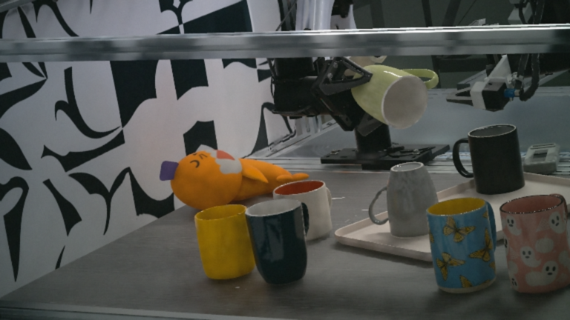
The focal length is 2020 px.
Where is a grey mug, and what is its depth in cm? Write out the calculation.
Location: (410, 213)
Edges: (394, 236), (416, 162)
Size in the image = sqrt((416 - 394)**2 + (236 - 162)**2) = 77 px
Real size ~ 12.1 cm
Depth = focal length * real size / size in the image = 2020 * 12.1 / 77 = 317.4 cm
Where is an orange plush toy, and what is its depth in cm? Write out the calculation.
Location: (221, 181)
Edges: (227, 152), (240, 199)
Size in the image = sqrt((240 - 227)**2 + (199 - 152)**2) = 49 px
Real size ~ 8.7 cm
Depth = focal length * real size / size in the image = 2020 * 8.7 / 49 = 358.7 cm
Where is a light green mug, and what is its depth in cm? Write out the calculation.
Location: (397, 110)
Edges: (371, 78), (426, 106)
Size in the image = sqrt((426 - 371)**2 + (106 - 78)**2) = 62 px
Real size ~ 9.3 cm
Depth = focal length * real size / size in the image = 2020 * 9.3 / 62 = 303.0 cm
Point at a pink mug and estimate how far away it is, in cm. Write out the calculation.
Location: (546, 219)
Edges: (531, 195), (544, 293)
Size in the image = sqrt((544 - 531)**2 + (293 - 195)**2) = 99 px
Real size ~ 14.3 cm
Depth = focal length * real size / size in the image = 2020 * 14.3 / 99 = 291.8 cm
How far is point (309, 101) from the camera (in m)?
3.08
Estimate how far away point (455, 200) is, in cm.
285.6
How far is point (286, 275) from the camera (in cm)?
297.1
